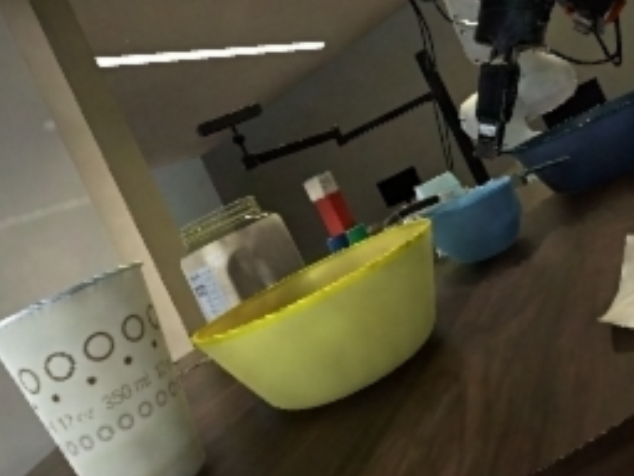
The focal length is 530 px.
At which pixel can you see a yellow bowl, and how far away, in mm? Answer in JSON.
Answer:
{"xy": [343, 318], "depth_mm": 283}

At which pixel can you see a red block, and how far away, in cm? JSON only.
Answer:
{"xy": [333, 214], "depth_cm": 75.6}

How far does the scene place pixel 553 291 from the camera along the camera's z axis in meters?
0.310

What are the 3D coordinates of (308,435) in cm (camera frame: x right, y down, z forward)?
(-0.4, 10.3, 29.0)

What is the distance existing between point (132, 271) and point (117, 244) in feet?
6.547

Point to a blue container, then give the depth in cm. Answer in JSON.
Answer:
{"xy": [491, 207], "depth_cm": 43.4}

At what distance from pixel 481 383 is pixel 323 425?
9.2 centimetres

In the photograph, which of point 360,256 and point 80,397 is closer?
point 80,397

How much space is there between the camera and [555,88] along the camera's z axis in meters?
1.046

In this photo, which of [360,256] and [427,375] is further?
[360,256]

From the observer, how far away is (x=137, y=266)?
12.69 inches

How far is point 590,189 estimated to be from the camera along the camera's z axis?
0.533 meters

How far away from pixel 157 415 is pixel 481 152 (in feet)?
1.404

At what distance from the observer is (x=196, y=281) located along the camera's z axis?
57.0 cm

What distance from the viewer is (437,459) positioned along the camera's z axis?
8.05 inches

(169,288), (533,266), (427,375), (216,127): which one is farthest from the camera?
(169,288)

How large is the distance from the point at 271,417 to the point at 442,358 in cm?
11.9

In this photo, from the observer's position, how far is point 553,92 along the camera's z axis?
3.446ft

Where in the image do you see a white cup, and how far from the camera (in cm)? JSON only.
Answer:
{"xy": [127, 432], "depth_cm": 29.6}

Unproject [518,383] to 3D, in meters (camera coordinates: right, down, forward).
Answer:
(0.087, 0.061, 0.228)

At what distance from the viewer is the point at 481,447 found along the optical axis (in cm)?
19.7
